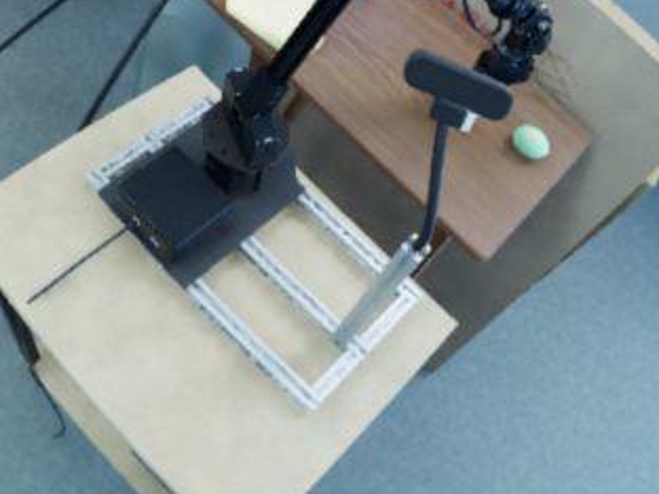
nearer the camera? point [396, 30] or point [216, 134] point [216, 134]
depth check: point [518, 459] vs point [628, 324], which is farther point [628, 324]
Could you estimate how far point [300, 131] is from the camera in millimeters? about 1423 millimetres
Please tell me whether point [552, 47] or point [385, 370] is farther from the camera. point [552, 47]
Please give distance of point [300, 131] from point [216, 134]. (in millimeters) about 677 millimetres
